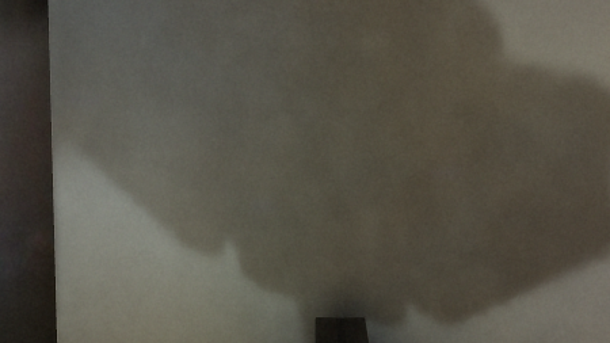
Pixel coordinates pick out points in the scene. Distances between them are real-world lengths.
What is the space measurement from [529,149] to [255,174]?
2.45 inches

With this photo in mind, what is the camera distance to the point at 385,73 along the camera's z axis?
0.17 meters

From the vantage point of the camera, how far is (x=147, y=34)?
0.626ft

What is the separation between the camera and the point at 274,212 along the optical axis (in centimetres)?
18.5

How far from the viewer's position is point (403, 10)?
0.17 m

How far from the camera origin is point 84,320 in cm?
20.4

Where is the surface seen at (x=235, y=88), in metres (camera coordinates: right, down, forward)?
(-0.016, -0.019, 0.185)

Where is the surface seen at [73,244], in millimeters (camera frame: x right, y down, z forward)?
(-59, 19, 203)

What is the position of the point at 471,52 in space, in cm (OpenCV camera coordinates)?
(3.5, -2.5, 16.7)

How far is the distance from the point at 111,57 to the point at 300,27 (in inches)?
1.94

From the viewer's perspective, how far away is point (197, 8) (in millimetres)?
186

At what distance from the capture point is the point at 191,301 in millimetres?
194

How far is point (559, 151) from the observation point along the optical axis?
163 millimetres

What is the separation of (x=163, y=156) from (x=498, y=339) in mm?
89

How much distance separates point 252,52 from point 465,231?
6.3 cm

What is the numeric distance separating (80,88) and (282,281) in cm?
7.0

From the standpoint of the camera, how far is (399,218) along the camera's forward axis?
175 millimetres

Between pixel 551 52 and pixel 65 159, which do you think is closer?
pixel 551 52

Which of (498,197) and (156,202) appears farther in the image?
(156,202)

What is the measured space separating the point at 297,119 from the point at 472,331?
6.1 centimetres

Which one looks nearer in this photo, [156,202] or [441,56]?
[441,56]
